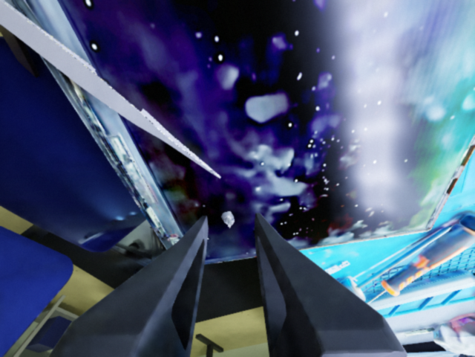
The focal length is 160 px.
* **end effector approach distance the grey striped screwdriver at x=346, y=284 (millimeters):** 5
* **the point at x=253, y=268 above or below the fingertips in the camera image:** below
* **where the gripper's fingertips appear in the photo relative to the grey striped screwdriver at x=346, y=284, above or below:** above
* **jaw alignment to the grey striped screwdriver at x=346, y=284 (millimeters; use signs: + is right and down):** 116, 94
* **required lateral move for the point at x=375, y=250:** right
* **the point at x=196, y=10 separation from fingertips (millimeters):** 108
